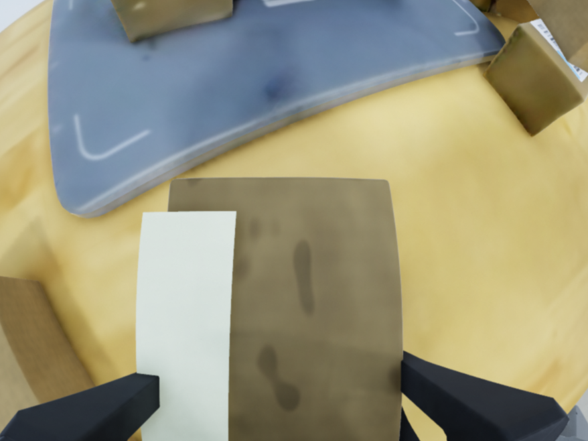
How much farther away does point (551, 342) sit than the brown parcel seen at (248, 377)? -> 120mm
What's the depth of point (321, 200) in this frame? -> 90mm
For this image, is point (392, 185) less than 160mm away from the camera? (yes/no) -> no
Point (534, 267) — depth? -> 211mm
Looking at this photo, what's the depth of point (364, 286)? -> 83mm
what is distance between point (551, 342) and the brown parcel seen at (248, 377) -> 290mm
